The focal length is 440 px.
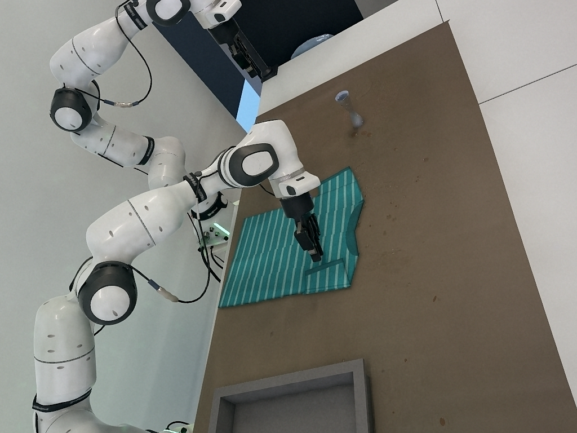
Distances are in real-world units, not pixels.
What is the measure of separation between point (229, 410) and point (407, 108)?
3.137 feet

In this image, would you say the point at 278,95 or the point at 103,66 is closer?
the point at 103,66

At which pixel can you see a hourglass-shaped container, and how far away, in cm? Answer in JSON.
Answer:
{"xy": [355, 118], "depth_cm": 136.7}

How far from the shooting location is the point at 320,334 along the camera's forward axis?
1007mm

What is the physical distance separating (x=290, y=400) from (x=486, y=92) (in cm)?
92.4

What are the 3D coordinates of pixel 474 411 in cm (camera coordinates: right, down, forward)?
(31.6, 33.0, 74.2)

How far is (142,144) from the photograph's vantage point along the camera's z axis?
137.6 cm

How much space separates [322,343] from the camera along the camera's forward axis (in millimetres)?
989

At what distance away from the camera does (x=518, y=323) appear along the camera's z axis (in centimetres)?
78.5

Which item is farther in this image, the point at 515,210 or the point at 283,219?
the point at 283,219

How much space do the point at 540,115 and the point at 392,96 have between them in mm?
463

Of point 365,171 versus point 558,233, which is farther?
point 365,171

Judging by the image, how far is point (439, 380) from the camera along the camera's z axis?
0.80 meters

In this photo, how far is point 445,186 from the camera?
1.05 metres

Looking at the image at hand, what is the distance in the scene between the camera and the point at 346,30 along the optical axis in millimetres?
1814

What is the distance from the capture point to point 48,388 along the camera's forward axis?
84.7 centimetres

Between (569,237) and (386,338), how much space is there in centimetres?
39.9

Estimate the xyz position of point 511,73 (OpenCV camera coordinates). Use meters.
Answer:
(0.589, -0.377, 1.156)
